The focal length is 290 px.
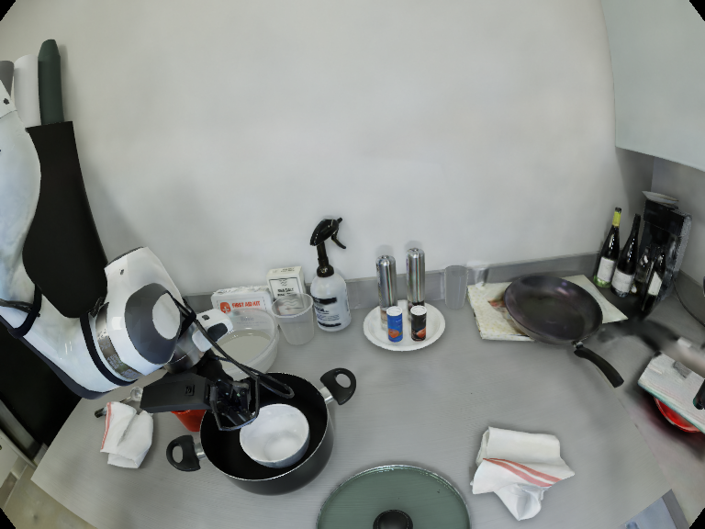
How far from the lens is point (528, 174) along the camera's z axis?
0.741m

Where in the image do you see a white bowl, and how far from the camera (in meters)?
(274, 442), 0.502 meters

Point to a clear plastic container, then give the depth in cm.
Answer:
(300, 326), 75.8 cm

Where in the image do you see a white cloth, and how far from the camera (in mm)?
(508,464), 346 mm

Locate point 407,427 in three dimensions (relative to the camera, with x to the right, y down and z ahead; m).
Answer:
(0.108, 0.323, 0.518)

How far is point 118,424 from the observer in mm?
489

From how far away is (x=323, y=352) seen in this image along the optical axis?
0.756 meters

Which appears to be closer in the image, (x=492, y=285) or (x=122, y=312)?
(x=122, y=312)

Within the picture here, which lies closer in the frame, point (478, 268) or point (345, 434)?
point (345, 434)

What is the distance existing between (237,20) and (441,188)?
74.3 centimetres

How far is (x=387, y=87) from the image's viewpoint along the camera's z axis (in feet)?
2.152

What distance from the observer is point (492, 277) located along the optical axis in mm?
871

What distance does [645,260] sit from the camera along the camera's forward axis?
0.645 metres

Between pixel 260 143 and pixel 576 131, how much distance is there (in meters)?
0.950

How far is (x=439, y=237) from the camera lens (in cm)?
83.5

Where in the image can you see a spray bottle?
(336, 307)

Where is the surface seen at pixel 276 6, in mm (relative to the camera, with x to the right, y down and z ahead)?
(-199, -677, 548)

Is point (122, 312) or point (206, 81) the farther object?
point (206, 81)

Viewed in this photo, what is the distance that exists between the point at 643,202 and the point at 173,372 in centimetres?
151.8

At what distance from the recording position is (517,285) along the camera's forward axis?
2.701 ft

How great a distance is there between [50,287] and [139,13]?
0.910m

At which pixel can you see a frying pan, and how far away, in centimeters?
(570, 309), 72.6 centimeters
